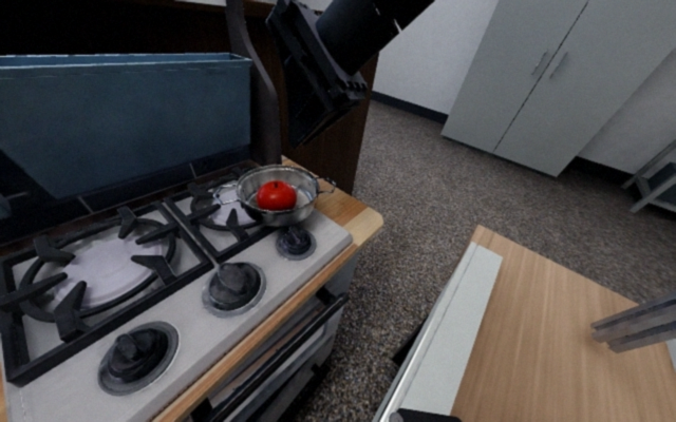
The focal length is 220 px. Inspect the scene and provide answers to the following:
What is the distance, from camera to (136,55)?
24.1cm

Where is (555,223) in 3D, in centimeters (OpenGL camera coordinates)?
(125.3, -7.0, -127.7)

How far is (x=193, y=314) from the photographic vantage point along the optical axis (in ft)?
0.650

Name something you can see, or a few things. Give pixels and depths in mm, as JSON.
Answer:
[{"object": "metal pot", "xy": [307, 191], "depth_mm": 313}, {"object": "stove knob", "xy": [143, 347], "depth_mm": 163}]

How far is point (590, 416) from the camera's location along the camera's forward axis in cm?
18.7

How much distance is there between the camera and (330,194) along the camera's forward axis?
0.370 m

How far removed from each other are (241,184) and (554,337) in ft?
1.269

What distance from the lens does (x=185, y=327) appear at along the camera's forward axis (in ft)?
0.623

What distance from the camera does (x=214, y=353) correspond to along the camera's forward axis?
0.594 feet

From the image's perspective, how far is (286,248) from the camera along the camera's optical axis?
0.826 ft

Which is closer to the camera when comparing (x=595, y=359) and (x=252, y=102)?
(x=595, y=359)

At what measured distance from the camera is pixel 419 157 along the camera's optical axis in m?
1.710

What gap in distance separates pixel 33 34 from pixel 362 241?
0.478 metres

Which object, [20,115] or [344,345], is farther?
[344,345]

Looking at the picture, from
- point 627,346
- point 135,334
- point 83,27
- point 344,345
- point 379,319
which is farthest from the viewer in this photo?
point 379,319

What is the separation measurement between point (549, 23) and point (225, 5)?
196.2 cm

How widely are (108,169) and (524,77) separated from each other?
2.148 m

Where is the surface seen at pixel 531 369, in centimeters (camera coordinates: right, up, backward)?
(18.2, -15.0, -20.8)
